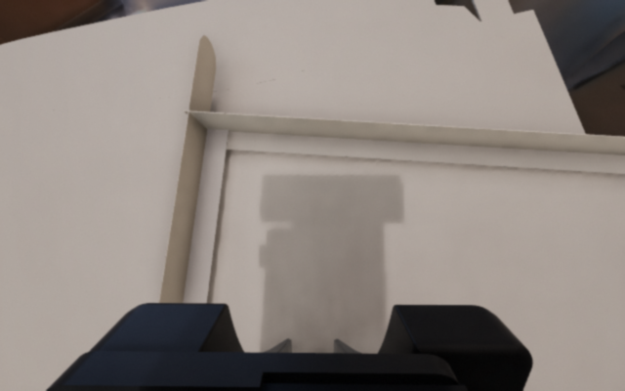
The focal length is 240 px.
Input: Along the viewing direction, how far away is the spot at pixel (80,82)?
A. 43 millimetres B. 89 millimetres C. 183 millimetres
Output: C.
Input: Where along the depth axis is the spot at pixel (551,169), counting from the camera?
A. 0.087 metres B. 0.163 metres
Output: B.
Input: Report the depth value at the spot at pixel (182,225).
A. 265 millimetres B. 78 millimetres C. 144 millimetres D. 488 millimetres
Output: C.
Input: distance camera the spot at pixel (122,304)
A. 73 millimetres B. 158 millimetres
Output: B.
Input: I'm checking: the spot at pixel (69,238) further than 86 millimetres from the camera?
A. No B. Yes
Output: B.
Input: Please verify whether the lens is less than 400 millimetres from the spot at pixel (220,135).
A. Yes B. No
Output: A.
